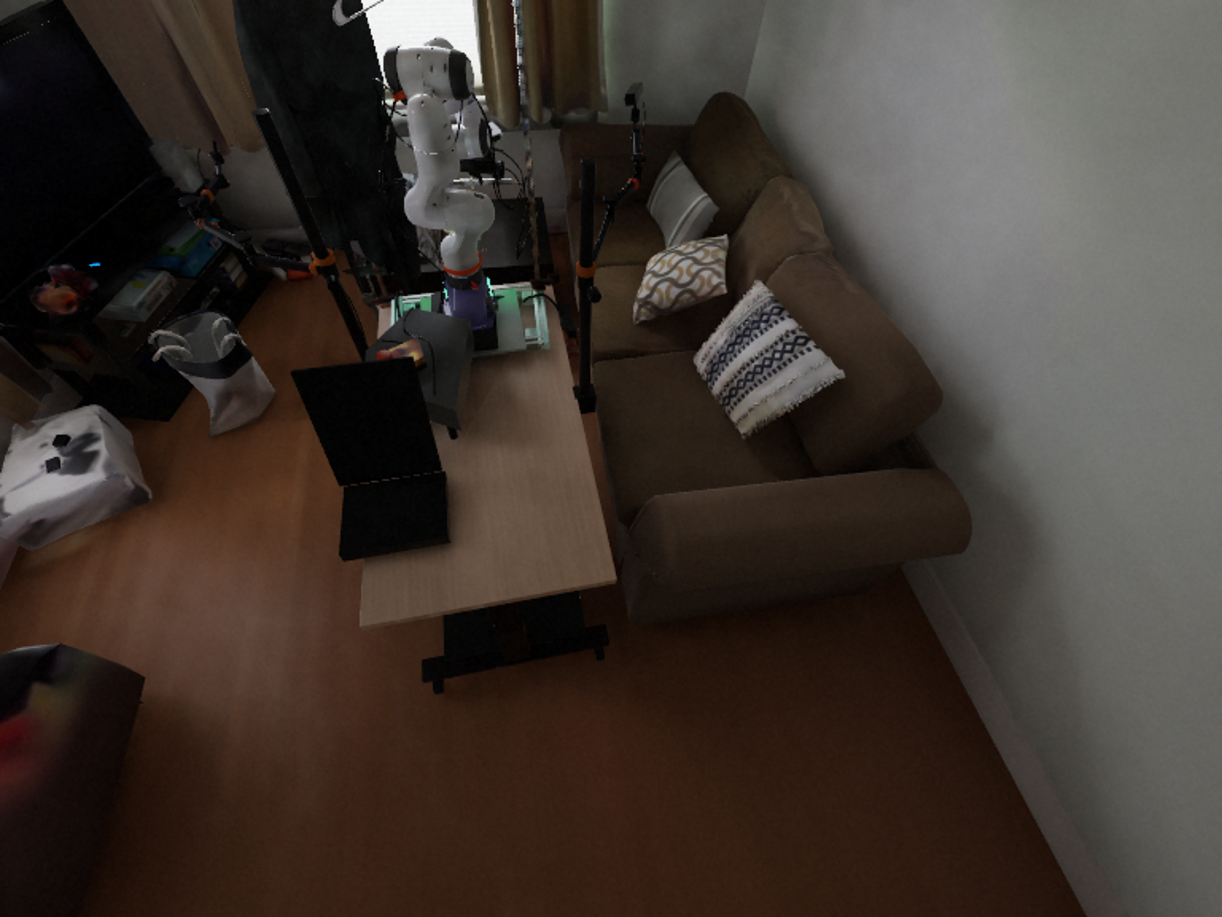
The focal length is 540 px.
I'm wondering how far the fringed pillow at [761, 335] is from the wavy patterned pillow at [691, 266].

0.50 m

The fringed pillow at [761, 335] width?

0.39 m

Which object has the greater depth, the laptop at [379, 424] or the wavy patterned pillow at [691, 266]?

the wavy patterned pillow

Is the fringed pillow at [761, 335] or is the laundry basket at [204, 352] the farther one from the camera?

the laundry basket

